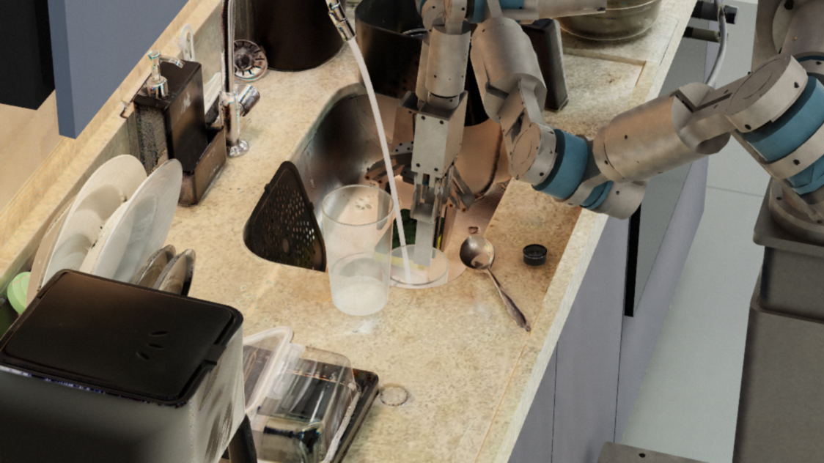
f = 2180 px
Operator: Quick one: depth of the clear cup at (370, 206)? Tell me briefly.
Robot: Looks like 255 centimeters.
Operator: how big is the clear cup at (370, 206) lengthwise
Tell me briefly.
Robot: Looks like 15 centimeters.
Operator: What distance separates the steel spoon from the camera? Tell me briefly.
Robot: Maybe 266 centimeters.
